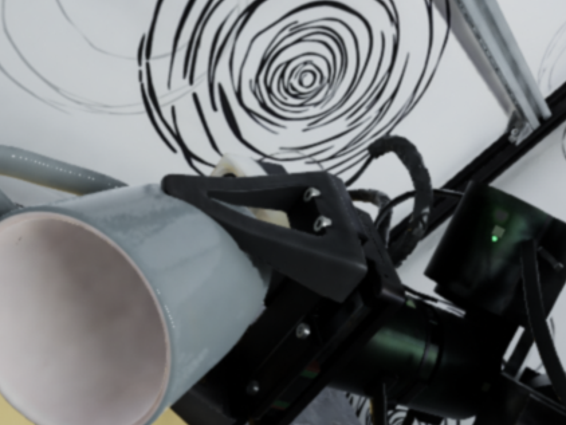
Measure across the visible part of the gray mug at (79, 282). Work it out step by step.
True size ≈ 8.8 cm
Edge pixels: (2, 398), (145, 183)
Size in the image = √((145 - 2)² + (398 - 183)²) = 258 px
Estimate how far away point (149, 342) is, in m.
0.27
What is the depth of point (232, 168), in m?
0.34
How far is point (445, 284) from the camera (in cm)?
33.1
